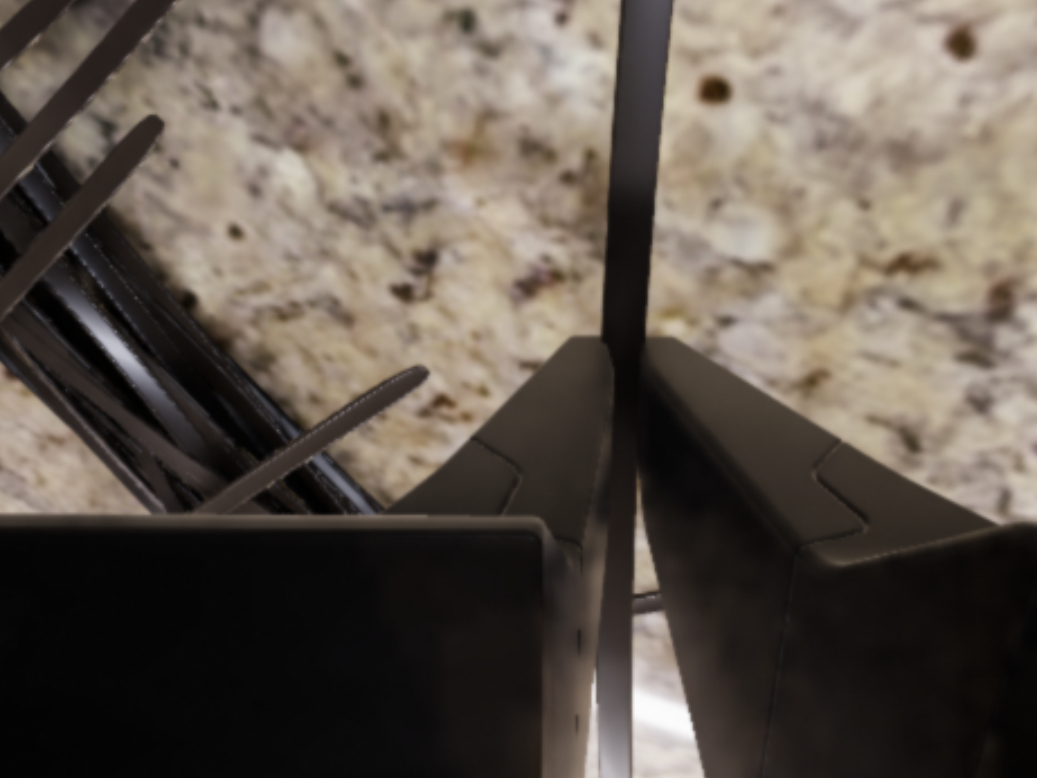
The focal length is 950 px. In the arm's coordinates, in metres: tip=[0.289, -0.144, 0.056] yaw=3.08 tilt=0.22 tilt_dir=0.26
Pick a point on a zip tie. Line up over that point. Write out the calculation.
Zip tie: pixel (127, 46)
Spot straight below the gripper: (657, 216)
Gap right in the image ≈ -0.083 m
Gap up in the image ≈ 0.026 m
Image right, in the arm's axes = (cos(yaw), sin(yaw)) = (cos(3.08), sin(3.08)) = (-0.998, 0.062)
Image up, in the arm's axes = (-sin(yaw), cos(yaw)) = (-0.062, -0.998)
Move = gap right × image right + gap up × image up = -0.083 × (-0.998, 0.062) + 0.026 × (-0.062, -0.998) = (0.081, -0.031) m
Target = tip + move = (0.289, -0.144) + (0.081, -0.031) = (0.370, -0.175) m
Length of the move = √(0.081² + (-0.031)²) = 0.087 m
Lined up before the move (within 0.02 m)? 0.087 ≥ 0.02, so no
